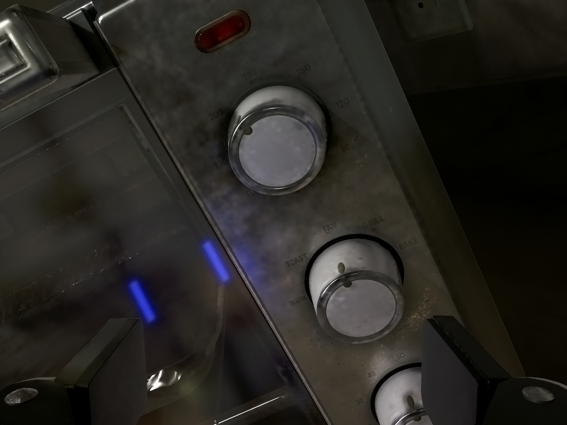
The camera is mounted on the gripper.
Is the point at (439, 56) nearer the camera than the point at (554, 315), or is it the reverse? Answer: The point at (554, 315)
What depth would a depth sensor at the camera report for the point at (184, 76)? Answer: 199 millimeters
How far does the camera sit from the point at (355, 258)? Answer: 206 millimeters
